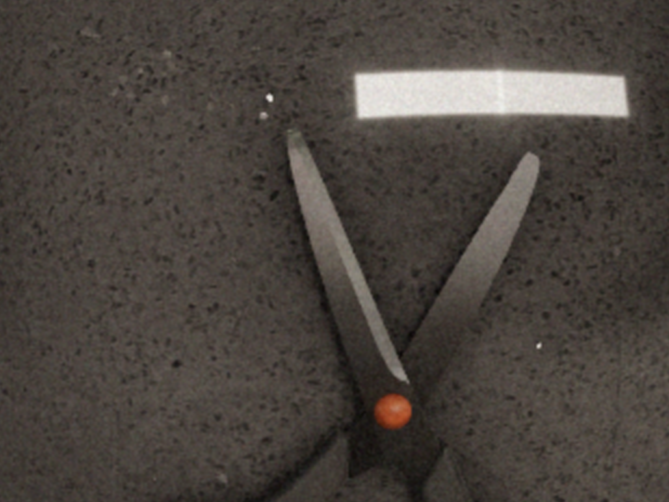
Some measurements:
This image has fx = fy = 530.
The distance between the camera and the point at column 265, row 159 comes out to 142 mm.
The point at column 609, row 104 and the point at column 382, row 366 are 100 mm apart.
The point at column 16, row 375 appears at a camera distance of 148 mm.
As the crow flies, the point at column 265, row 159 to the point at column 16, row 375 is 106 mm.
